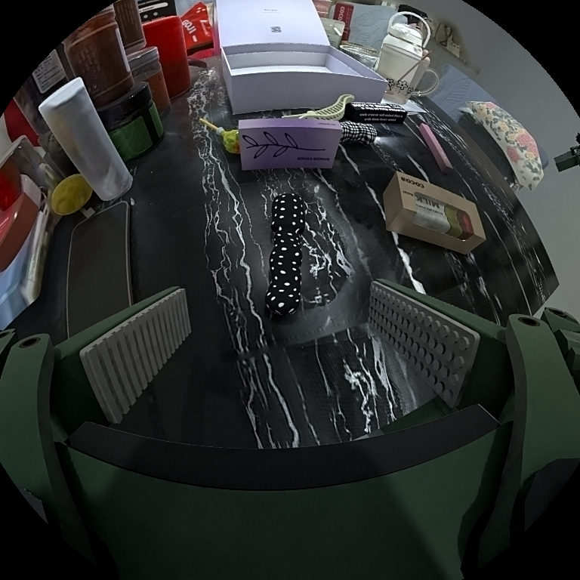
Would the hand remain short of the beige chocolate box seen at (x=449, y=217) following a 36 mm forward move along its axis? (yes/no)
yes
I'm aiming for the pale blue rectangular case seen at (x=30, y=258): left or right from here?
left
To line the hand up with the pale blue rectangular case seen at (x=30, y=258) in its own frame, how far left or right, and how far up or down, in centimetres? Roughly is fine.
24 left and 3 up
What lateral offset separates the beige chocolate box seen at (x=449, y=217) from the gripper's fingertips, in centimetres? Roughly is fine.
15 right
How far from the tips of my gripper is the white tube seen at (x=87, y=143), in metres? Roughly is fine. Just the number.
0.21
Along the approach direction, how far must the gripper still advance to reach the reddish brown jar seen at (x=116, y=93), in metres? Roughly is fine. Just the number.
0.07
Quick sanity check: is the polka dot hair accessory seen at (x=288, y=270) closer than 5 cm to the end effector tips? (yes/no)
yes
